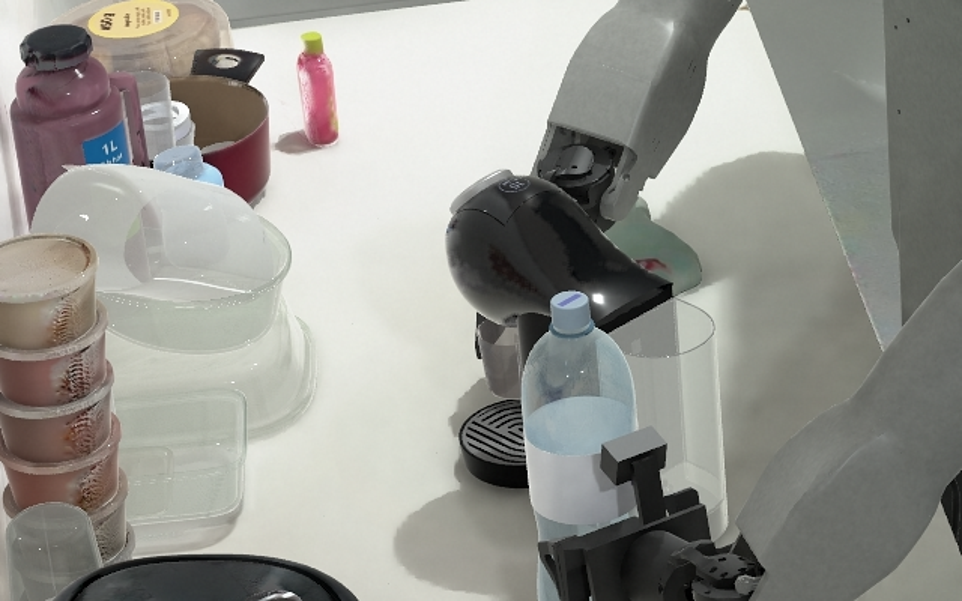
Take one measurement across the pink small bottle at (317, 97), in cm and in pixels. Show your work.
Real span ≈ 9.0 cm
Opposite edges: (313, 57), (323, 145)
Span in the image = √((323 - 313)² + (145 - 57)²) = 89 px
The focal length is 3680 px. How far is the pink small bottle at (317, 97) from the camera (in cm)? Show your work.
Distance from the camera = focal length · real span / span in the image = 3680 · 9.0 / 89 = 372.1 cm
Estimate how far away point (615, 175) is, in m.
3.165
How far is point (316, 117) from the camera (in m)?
3.549
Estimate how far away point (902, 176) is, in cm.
305.5
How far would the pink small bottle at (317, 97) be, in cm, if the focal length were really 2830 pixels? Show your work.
Distance from the camera = focal length · real span / span in the image = 2830 · 9.0 / 89 = 286.2 cm
